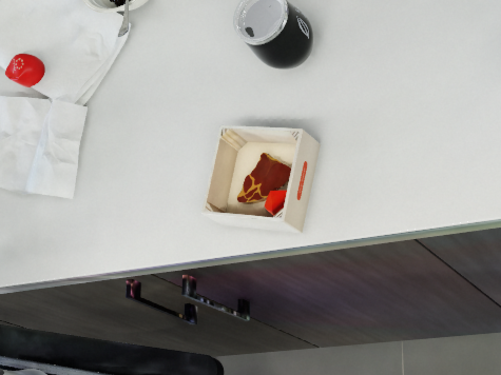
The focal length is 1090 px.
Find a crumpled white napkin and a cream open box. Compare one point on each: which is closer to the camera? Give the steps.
Crumpled white napkin: pixel (49, 138), depth ≈ 175.9 cm
Cream open box: pixel (242, 153), depth ≈ 159.3 cm
Comparison: 159.3 < 175.9
Answer: cream open box
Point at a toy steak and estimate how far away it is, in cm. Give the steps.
Position in the image: (269, 176)
Edges: (249, 204), (279, 161)
Apparent size = √((279 - 249)² + (204 - 161)²) = 52 px
True size ≈ 7.5 cm
Depth = focal length · true size / apparent size = 1090 · 7.5 / 52 = 157.2 cm
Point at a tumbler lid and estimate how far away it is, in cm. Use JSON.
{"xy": [246, 11], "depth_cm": 151.8}
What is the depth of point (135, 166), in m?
1.696
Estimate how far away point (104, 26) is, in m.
1.767
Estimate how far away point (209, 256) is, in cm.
159.0
